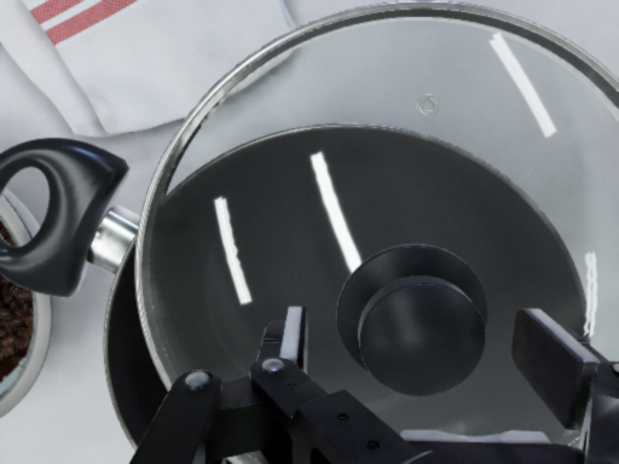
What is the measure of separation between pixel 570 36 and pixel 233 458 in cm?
31.7

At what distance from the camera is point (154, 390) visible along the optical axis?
0.275m

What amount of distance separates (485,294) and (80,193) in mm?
184

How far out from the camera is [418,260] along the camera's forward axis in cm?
17.4

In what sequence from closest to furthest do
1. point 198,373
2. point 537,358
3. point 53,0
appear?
point 198,373 < point 537,358 < point 53,0

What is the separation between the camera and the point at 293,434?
9.6cm

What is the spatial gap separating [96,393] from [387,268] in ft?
0.969

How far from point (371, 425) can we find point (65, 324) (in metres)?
0.327

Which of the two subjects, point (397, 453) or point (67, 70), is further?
point (67, 70)

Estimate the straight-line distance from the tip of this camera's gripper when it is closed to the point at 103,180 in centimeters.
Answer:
15.0

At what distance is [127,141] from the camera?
307mm

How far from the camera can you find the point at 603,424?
8.7 cm

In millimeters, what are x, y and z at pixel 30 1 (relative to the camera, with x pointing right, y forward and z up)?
(-171, 275, 142)

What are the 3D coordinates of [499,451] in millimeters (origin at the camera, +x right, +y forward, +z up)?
(38, 89, -44)

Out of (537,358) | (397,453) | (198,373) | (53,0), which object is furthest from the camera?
(53,0)

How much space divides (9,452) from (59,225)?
0.930 feet

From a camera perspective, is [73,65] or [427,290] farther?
[73,65]

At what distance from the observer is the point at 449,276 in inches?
6.84

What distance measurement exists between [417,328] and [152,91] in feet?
0.745

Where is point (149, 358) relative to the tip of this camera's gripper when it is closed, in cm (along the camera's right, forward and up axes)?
(-13.6, 11.0, -4.5)

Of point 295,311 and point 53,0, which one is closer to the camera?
point 295,311

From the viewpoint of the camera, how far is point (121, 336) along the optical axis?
242 millimetres

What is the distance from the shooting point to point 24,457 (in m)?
0.376

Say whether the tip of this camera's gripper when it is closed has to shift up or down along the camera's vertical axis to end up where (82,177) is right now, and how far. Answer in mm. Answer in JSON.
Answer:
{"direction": "up", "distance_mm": 59}

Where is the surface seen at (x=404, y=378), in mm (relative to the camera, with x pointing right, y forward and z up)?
(34, 162, -53)

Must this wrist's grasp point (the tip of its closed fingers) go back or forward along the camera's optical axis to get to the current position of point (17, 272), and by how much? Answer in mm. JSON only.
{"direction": "forward", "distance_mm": 48}

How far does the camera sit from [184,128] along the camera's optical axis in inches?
7.36
